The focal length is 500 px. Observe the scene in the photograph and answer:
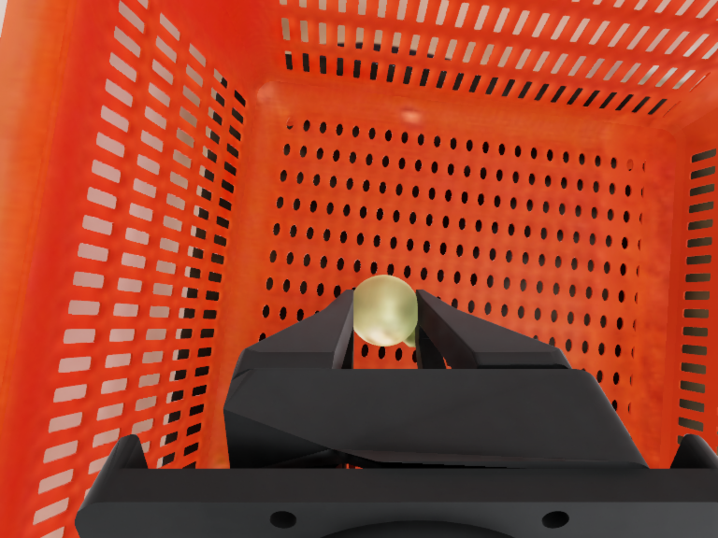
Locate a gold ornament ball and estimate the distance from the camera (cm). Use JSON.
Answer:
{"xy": [385, 295], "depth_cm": 16.1}

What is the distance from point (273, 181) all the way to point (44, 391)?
0.119m

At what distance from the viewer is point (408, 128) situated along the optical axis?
0.213m

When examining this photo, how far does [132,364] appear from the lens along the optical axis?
0.147m

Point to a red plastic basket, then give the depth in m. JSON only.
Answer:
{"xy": [54, 66], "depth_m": 0.114}

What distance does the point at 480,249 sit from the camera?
0.687 feet

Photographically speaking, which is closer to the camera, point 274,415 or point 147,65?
point 274,415

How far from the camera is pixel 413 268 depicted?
208 mm

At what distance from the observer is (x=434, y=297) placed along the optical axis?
0.157 m

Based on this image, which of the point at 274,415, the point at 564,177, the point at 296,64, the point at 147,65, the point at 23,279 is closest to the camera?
the point at 274,415

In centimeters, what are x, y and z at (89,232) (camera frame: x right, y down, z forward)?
(-6.8, -0.9, 12.6)

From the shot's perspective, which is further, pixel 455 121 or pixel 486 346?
pixel 455 121

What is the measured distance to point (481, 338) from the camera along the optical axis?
0.359 ft

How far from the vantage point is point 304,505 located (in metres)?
0.072

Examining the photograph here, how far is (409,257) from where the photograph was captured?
20.8 cm

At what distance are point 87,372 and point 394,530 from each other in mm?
95

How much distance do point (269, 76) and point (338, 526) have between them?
182 millimetres

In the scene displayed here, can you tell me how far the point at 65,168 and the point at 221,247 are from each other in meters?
0.079

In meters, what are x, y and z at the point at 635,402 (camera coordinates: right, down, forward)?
(0.114, 0.055, 0.206)
